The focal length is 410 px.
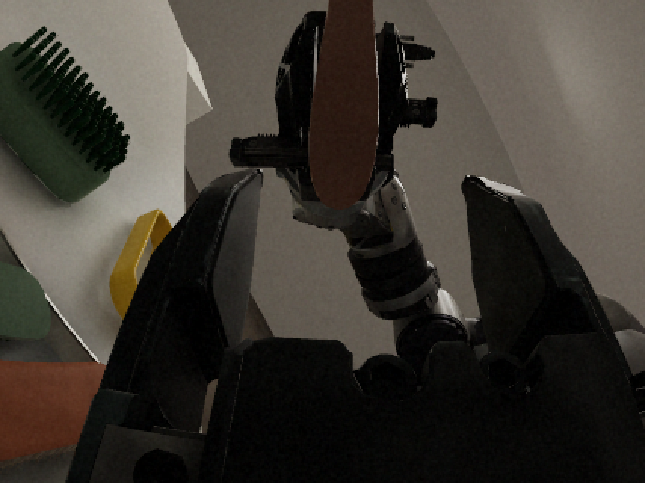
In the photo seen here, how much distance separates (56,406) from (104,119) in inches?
7.58

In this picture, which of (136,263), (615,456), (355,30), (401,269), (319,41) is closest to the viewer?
(615,456)

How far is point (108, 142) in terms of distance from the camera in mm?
234

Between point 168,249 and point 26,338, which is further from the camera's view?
point 26,338

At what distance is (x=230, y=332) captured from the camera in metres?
0.07

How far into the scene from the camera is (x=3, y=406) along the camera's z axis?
9.5 centimetres

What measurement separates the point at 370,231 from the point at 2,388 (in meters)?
0.27

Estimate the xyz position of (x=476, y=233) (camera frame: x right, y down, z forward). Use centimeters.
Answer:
(3.8, -0.2, 9.6)

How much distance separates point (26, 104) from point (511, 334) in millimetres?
257

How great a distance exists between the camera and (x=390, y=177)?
245 millimetres

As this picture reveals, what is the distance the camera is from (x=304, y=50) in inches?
4.88

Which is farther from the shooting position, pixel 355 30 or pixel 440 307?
pixel 440 307

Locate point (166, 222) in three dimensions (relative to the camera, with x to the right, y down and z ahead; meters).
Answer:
(-0.138, -0.017, 0.343)

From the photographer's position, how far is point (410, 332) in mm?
337

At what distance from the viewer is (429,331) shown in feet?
1.08

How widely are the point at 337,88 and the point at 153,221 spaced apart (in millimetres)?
234

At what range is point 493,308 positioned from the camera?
0.270ft

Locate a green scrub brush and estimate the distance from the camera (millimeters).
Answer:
(37,110), 193 millimeters
